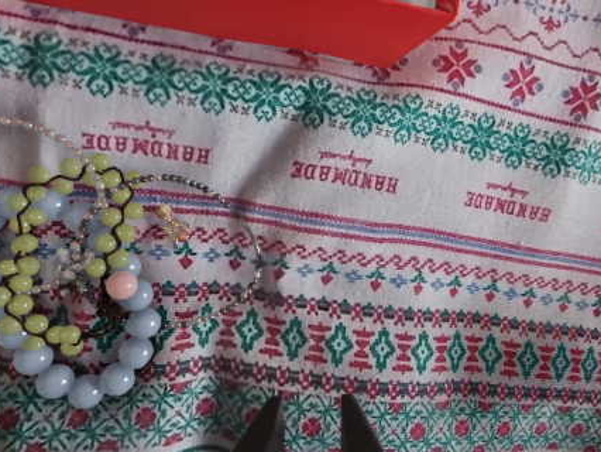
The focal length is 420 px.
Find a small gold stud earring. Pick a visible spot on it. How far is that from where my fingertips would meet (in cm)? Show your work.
Where the fingertips would meet: pixel (312, 414), depth ≈ 10.3 cm
Small gold stud earring: pixel (164, 208), depth ≈ 15.3 cm
Ahead = object depth - fingertip depth = 15.3 - 10.3 = 5.0 cm
Right of the fingertips ≈ -5.7 cm
Down from the fingertips ≈ -5.2 cm
Straight-line distance = √(ahead² + right² + down²) = √(5.0² + (-5.7)² + (-5.2)²) = 9.2 cm
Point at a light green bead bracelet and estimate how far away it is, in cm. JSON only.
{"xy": [17, 274], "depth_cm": 14.6}
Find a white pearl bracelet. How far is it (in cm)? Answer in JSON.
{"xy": [83, 160], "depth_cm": 14.1}
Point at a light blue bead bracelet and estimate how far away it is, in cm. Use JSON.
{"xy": [123, 380], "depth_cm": 15.0}
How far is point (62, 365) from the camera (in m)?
0.15
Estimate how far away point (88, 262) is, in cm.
14.5
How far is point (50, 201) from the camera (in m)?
0.14
